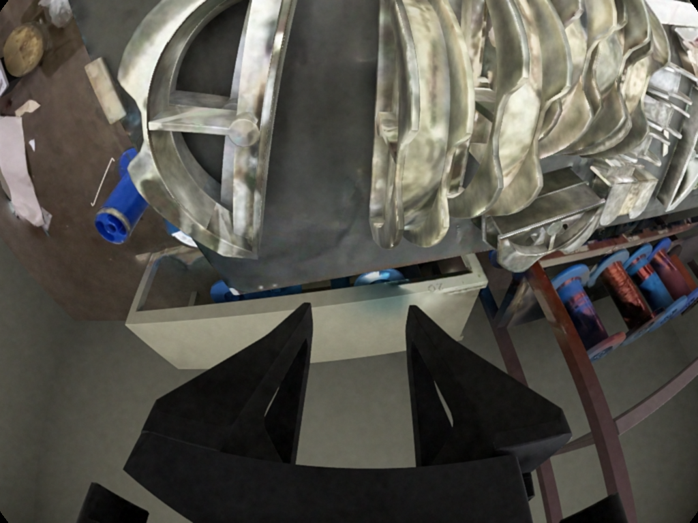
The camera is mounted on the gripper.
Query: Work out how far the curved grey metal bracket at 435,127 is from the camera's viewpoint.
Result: 12.8 cm
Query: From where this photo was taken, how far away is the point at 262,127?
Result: 13.1 cm
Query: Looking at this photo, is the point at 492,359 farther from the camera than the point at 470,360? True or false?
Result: true
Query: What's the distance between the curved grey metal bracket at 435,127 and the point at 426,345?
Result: 10.1 cm
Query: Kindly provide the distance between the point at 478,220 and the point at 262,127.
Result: 21.7 cm
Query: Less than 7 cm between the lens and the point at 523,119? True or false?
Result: false
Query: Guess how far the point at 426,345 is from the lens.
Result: 8.5 cm
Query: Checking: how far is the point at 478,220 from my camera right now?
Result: 26.6 cm
